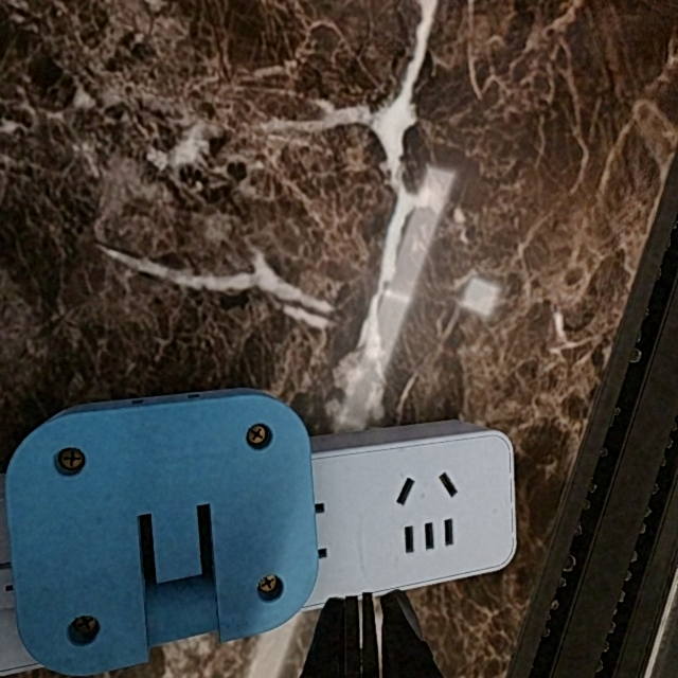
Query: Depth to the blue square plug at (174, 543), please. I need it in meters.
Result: ~0.117 meters
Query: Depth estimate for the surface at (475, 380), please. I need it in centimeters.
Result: ~18.9 centimeters
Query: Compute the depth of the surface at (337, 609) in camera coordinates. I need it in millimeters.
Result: ~86 millimeters
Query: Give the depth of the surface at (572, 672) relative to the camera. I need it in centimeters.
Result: ~20.5 centimeters
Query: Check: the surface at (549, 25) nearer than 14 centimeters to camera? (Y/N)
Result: N
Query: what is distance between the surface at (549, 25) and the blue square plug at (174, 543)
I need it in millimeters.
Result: ~209 millimeters
